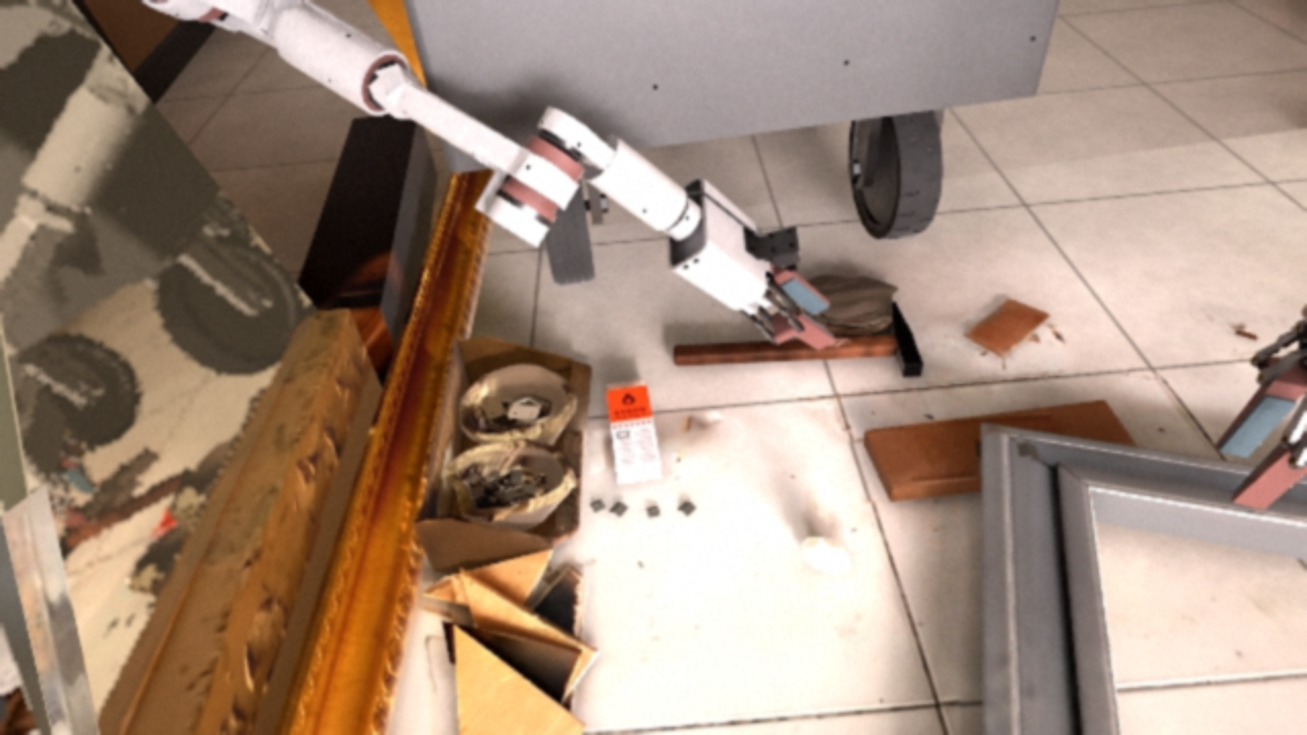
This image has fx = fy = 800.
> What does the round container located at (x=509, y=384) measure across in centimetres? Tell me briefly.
10.5 centimeters wide.
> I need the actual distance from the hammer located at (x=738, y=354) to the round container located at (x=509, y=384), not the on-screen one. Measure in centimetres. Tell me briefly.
It's about 22.7 centimeters.
